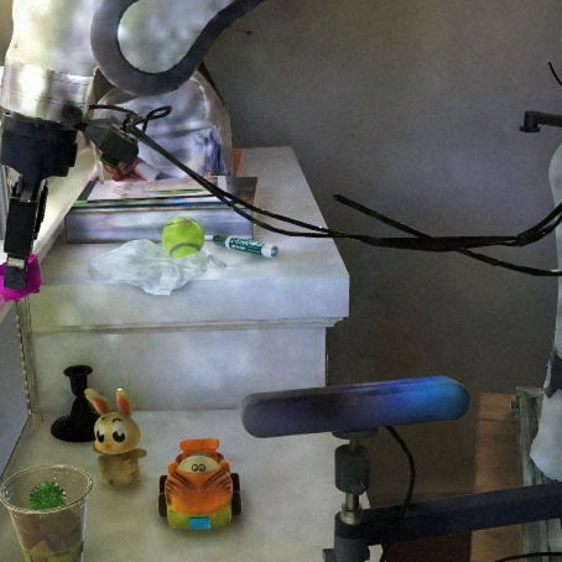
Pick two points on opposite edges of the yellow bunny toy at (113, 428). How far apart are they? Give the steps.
True size ≈ 11.4 cm
Edge pixels: (105, 398), (129, 484)
Size in pixels = sqrt((129 - 105)^2 + (484 - 398)^2) = 89 px
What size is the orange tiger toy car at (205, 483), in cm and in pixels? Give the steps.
True size ≈ 10.0 cm
Edge pixels: (158, 487), (239, 481)
Size in pixels = sqrt((239 - 158)^2 + (487 - 481)^2) = 81 px
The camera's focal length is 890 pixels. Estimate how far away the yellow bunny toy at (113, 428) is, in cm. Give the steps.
Distance = focal length * true size / size in pixels = 890 * 11.4 / 89 = 114.0 cm
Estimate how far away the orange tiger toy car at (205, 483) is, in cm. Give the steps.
Distance = focal length * true size / size in pixels = 890 * 10.0 / 81 = 109.9 cm
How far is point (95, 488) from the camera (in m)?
1.14
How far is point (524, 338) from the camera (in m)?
2.39
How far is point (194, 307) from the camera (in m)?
1.25
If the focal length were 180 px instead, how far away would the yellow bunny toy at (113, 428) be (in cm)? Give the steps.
Distance = focal length * true size / size in pixels = 180 * 11.4 / 89 = 23.1 cm
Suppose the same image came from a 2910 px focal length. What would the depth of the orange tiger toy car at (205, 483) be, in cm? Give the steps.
Distance = focal length * true size / size in pixels = 2910 * 10.0 / 81 = 359.3 cm
